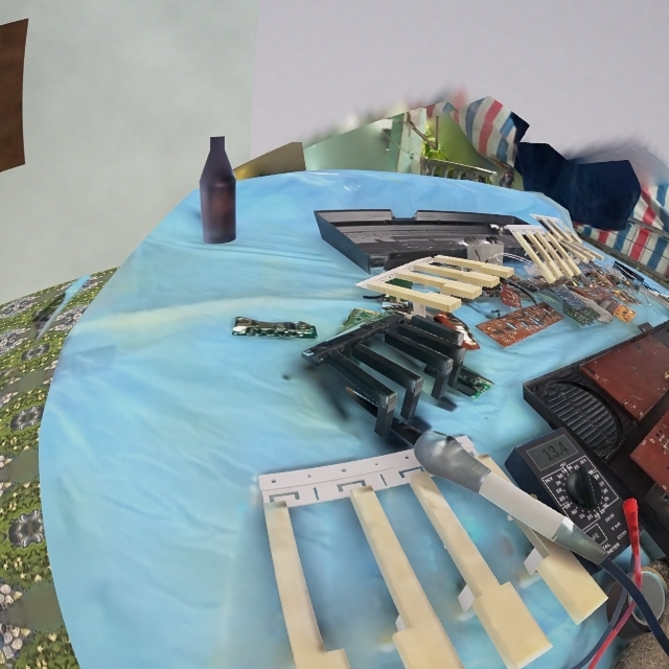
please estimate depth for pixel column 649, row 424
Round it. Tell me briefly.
Maybe 0.24 meters.
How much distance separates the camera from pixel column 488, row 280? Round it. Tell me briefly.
Approximately 0.38 meters.
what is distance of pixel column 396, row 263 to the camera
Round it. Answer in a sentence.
That's 0.51 meters.
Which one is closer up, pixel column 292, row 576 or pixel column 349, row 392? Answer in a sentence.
Pixel column 292, row 576 is closest.
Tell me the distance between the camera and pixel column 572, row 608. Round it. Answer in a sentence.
I'd say 0.10 meters.
